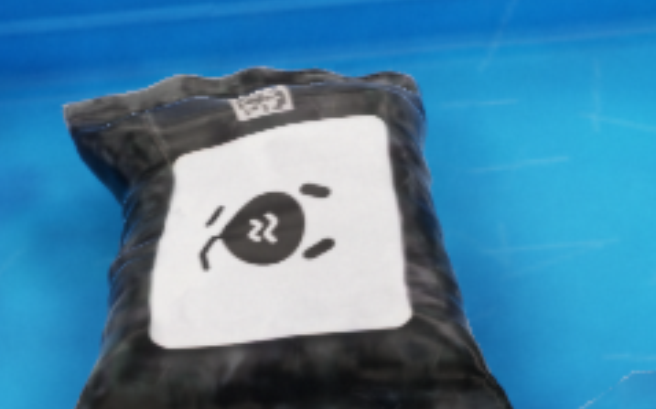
Compute the depth of pixel (45,303) in camera coordinates. (in inches)
Answer:
22.9 in
how far apart pixel (558,396) and pixel (223,341)
(in inches)
Answer:
2.9 in
distance pixel (67,391) and pixel (610,37)
(in inches)
Answer:
6.7 in
Depth estimate for pixel (610,37), please. (in inches)
Answer:
25.2 in
Give an estimate of the distance between pixel (45,303) and pixel (492,402). (in inches)
Answer:
4.5 in
